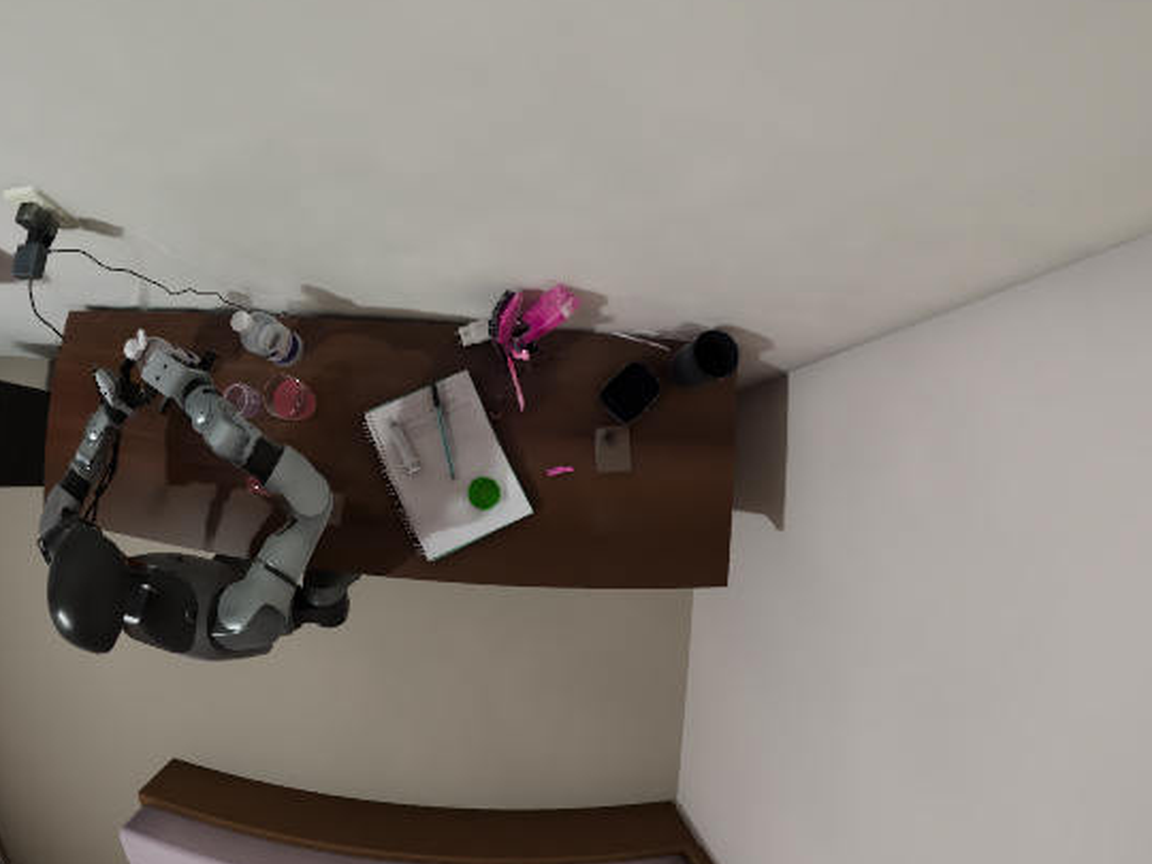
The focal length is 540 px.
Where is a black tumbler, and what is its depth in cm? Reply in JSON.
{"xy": [709, 350], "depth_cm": 100.5}
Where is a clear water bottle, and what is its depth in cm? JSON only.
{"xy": [276, 338], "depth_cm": 73.0}
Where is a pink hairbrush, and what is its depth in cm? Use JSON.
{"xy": [562, 306], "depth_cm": 75.4}
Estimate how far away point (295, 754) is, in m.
1.35
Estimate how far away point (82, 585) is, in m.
0.32
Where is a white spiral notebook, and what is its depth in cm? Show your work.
Location: (472, 446)
Edges: (410, 392), (478, 539)
Size in pixels = √((478 − 410)² + (539 − 392)²) = 162 px
Real size ≈ 28.2 cm
Distance from the camera = focal length × real size / size in pixels = 540 × 28.2 / 162 = 94.0 cm
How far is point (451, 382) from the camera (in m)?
0.91
